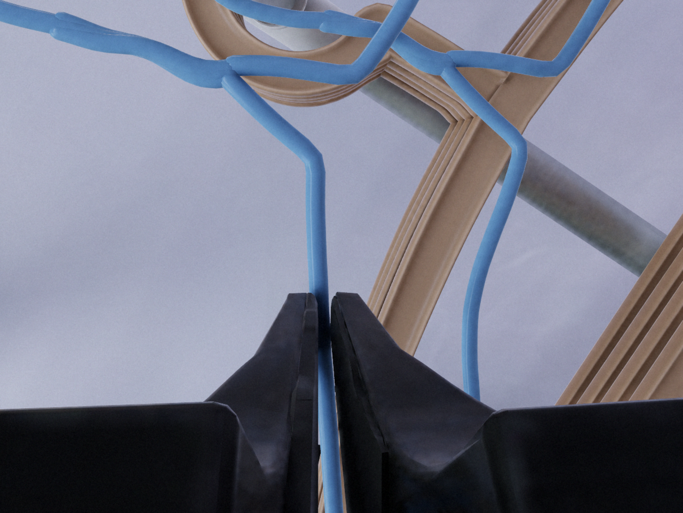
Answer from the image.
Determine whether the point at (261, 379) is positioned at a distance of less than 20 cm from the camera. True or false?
true
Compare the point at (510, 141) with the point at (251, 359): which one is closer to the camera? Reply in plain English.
That's the point at (251, 359).
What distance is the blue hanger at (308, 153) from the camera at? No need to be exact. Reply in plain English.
Looks like 15 cm.
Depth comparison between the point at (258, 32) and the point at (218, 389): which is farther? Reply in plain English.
It would be the point at (258, 32).
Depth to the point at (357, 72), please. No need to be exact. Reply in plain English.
About 15 cm.
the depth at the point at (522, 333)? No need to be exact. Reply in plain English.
77 cm from the camera.
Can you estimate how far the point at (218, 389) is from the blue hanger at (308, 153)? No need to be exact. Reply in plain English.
Around 6 cm.
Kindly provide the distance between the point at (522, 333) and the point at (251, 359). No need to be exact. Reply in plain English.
I'd say 69 cm.
